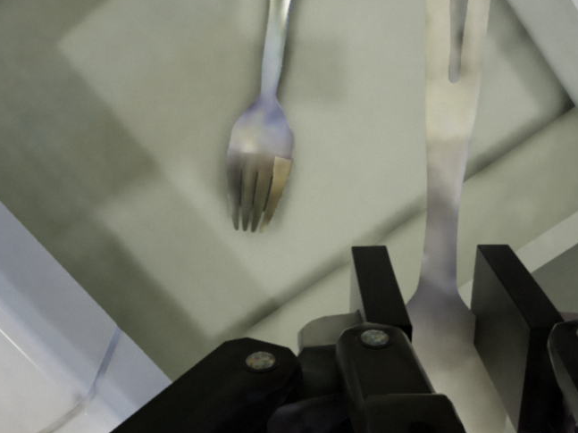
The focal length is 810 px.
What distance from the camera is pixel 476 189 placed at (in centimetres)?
40.3

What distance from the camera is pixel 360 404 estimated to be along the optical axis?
0.109 metres

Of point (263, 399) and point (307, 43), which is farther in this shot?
point (307, 43)

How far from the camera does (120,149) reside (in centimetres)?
41.5

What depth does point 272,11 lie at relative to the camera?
0.379 metres

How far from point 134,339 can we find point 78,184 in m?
0.095

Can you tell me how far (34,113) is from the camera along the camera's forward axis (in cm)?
40.8

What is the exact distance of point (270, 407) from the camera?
0.114m

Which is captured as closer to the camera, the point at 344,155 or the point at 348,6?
the point at 348,6

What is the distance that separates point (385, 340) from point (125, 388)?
0.175 meters

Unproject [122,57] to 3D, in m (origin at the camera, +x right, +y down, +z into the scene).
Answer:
(-0.082, -0.078, 0.398)

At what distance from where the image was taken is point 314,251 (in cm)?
43.5

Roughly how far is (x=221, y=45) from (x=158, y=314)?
0.154 metres

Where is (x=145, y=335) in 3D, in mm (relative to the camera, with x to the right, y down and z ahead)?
(-81, 67, 453)

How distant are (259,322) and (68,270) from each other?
109 millimetres

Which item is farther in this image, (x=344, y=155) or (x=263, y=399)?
(x=344, y=155)

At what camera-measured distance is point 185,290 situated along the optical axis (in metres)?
0.443
